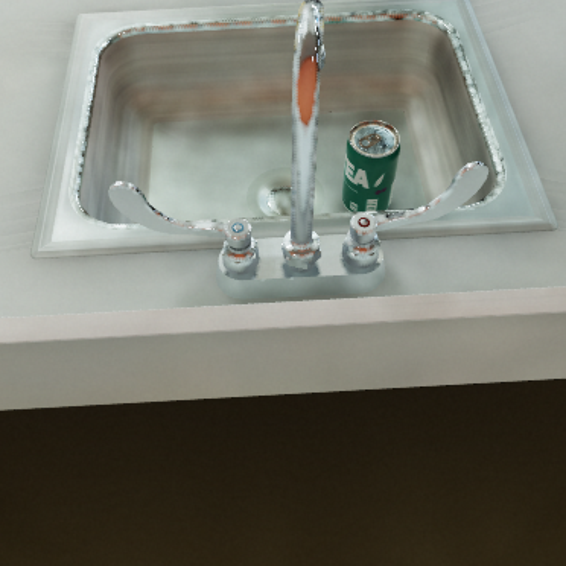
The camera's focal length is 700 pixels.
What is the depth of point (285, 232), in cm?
65.2
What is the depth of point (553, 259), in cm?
62.6
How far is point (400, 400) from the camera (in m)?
0.577
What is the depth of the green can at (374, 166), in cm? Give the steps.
Actual span ≈ 5.4 cm
Endpoints: (345, 164), (396, 168)
Apparent span = √((396 - 345)² + (168 - 164)²) = 51 px
Distance = focal length · actual span / apparent span = 700 · 5.4 / 51 = 74.1 cm
